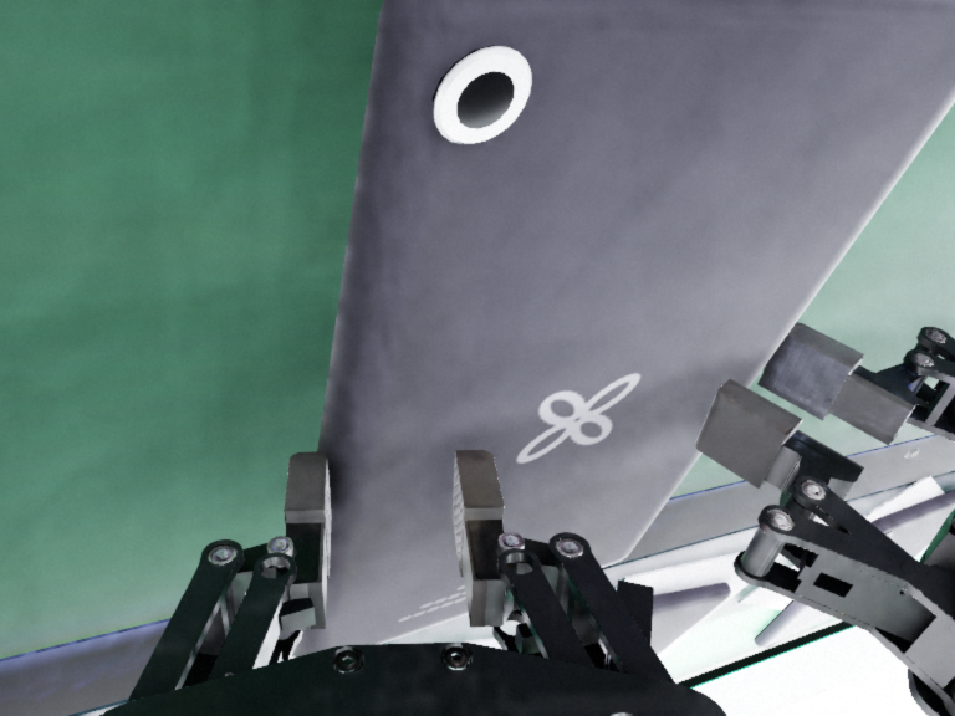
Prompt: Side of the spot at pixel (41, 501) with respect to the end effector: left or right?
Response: left

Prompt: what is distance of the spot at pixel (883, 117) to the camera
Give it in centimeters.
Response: 15.2 centimetres

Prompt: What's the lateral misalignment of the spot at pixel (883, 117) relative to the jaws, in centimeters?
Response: 9.0 centimetres to the right

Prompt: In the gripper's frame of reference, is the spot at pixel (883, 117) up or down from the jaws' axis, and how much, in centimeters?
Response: 7.3 centimetres up

